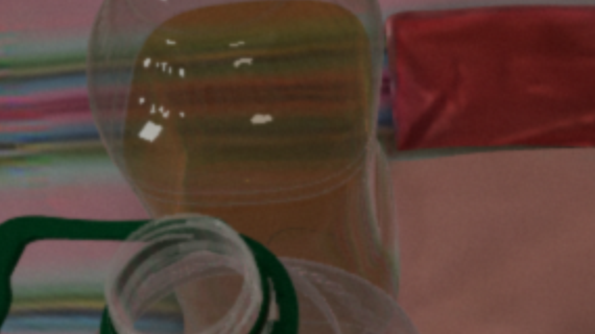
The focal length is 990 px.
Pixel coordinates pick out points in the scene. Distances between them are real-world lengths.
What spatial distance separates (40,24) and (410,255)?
0.310 m

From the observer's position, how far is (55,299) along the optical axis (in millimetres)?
560

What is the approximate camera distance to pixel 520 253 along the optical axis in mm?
540

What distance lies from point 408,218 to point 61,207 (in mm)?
207

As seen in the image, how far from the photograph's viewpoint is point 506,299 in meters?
0.526

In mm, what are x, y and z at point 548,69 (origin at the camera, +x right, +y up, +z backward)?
(151, 58, -590)

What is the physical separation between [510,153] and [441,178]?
4.4 cm

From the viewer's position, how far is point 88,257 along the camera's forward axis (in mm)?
573

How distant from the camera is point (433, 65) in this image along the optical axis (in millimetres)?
597

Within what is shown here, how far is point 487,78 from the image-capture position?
0.591 meters

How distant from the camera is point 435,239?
21.71 inches

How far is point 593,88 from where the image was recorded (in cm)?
58.2

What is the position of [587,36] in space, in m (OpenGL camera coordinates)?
(0.177, 0.080, -0.597)

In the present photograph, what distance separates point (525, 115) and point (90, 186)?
264 mm
